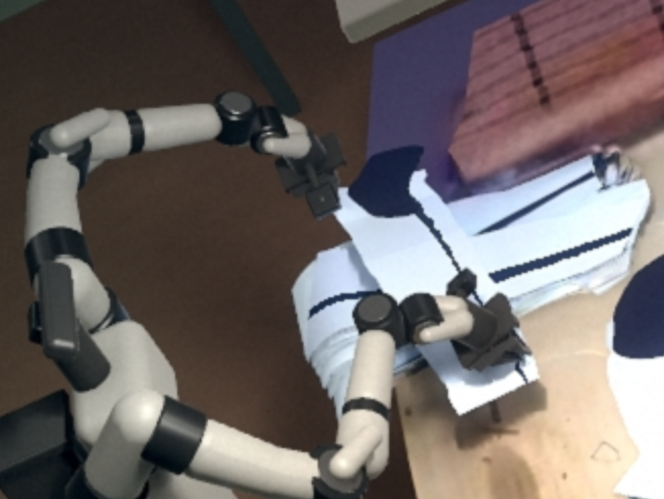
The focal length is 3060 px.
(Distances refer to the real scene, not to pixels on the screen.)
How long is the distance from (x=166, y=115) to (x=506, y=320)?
1.925 feet

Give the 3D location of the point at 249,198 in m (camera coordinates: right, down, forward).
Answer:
(-0.172, -0.106, 6.383)

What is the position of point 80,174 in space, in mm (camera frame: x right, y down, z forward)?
(-354, -106, 4301)

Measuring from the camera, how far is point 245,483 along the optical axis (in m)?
3.914

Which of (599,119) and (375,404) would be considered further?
(599,119)

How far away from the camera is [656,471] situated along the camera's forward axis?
417.8cm

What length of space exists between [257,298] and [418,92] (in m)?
1.160

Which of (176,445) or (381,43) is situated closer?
(176,445)

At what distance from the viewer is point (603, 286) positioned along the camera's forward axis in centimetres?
449.6

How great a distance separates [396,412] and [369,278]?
1.085 metres

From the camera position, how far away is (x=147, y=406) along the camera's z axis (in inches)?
152.55

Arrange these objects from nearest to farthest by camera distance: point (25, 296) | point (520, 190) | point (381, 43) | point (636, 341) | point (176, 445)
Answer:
point (176, 445) → point (636, 341) → point (520, 190) → point (381, 43) → point (25, 296)

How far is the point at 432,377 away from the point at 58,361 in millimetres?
726

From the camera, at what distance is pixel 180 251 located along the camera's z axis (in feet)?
20.871

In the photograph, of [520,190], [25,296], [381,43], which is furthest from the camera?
[25,296]

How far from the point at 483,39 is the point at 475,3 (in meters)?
0.362

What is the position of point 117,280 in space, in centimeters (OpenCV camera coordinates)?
(-44.9, 6.4, 639.0)

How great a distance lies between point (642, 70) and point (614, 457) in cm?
68.8

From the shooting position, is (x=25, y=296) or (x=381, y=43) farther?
(x=25, y=296)

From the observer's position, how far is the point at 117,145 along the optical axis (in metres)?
4.354

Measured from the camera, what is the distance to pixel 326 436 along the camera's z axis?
226.37 inches

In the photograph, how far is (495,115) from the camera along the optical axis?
4696mm

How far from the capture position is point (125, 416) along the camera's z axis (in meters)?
3.873
